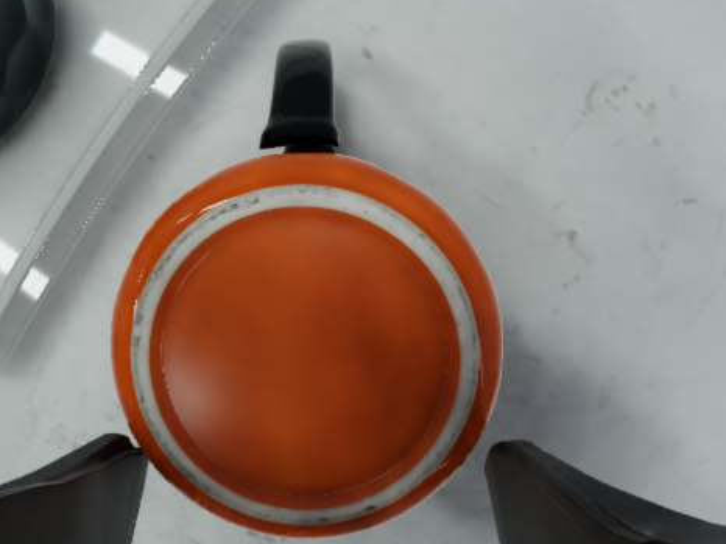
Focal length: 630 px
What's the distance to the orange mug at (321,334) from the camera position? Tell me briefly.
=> The orange mug at (321,334) sits about 12.3 centimetres away.
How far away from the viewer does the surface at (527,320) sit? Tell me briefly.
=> The surface at (527,320) sits about 21.2 centimetres away.
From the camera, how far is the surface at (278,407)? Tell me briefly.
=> Roughly 12.4 centimetres.
